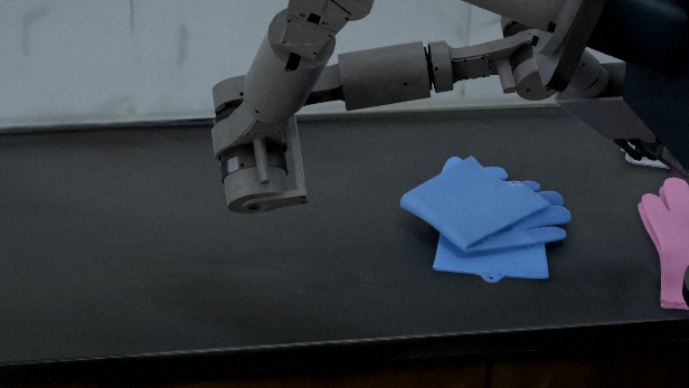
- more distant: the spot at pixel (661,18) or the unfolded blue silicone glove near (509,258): The unfolded blue silicone glove near (509,258).
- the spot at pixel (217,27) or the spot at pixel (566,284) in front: The spot at pixel (566,284).
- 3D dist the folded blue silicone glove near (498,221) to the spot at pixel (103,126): 2 feet.
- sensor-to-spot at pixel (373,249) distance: 7 feet.
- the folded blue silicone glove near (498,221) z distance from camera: 7 feet.
